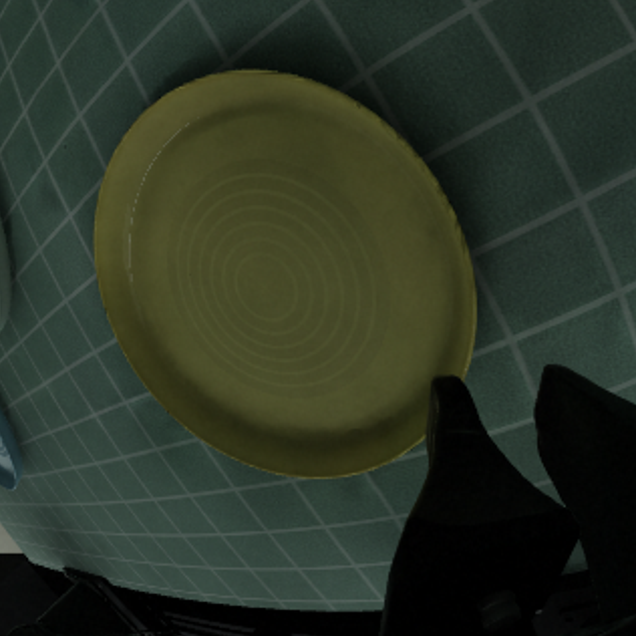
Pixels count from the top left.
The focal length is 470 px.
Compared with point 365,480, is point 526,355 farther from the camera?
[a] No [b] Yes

a

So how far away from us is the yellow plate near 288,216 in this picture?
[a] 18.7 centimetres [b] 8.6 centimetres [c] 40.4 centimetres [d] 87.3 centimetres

a

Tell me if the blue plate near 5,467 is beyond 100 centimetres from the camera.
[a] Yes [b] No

b

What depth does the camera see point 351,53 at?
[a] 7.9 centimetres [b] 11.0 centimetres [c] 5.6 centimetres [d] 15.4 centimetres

d

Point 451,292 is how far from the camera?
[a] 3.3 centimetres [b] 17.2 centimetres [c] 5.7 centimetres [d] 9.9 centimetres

b

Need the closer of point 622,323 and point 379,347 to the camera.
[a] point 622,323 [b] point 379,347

a

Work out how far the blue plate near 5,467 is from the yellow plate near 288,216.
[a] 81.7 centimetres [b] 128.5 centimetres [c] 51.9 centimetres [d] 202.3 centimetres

c

